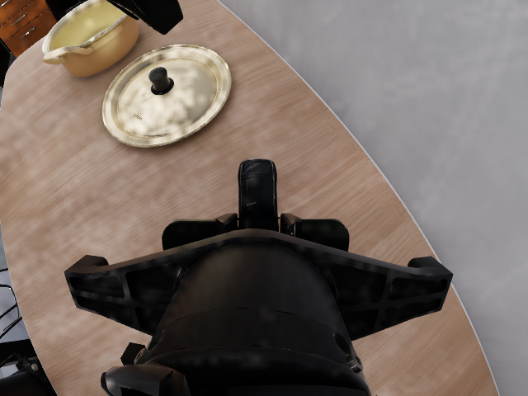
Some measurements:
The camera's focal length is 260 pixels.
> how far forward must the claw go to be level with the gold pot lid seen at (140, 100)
about 11.5 centimetres
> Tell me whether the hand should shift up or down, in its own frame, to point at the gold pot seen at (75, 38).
up
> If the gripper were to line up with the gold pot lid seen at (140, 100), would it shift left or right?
left
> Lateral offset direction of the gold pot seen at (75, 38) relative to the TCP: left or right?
left
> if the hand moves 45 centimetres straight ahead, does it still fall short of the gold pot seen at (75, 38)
no
